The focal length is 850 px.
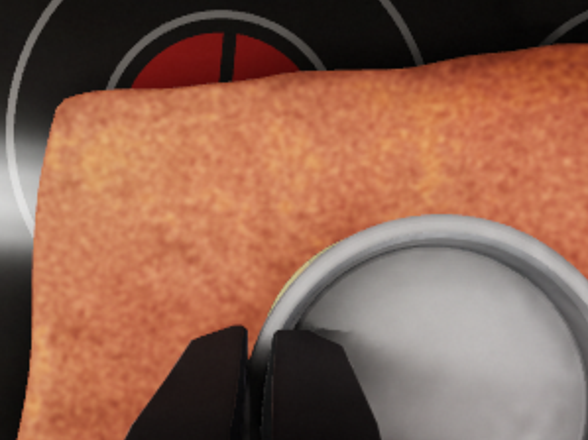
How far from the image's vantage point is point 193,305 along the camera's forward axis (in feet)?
0.668

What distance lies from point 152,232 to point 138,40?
0.162ft

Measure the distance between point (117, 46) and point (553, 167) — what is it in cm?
11.1

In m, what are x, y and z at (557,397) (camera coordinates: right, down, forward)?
(0.046, 0.031, 0.148)

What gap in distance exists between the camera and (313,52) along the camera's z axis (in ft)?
0.701

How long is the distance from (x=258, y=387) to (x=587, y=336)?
5.6 cm

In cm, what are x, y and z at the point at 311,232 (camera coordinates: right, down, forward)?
(0.4, 0.3, 20.4)

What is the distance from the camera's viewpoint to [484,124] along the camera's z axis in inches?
8.02

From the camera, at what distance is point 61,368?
0.204 metres

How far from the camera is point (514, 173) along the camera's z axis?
0.203m

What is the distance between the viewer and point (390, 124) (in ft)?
0.671

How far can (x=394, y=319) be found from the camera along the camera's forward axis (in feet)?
0.486

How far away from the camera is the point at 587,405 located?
0.148 metres

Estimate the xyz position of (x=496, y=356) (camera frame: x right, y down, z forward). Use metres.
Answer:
(0.035, 0.024, 0.148)

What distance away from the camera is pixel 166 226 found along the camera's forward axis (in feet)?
0.669
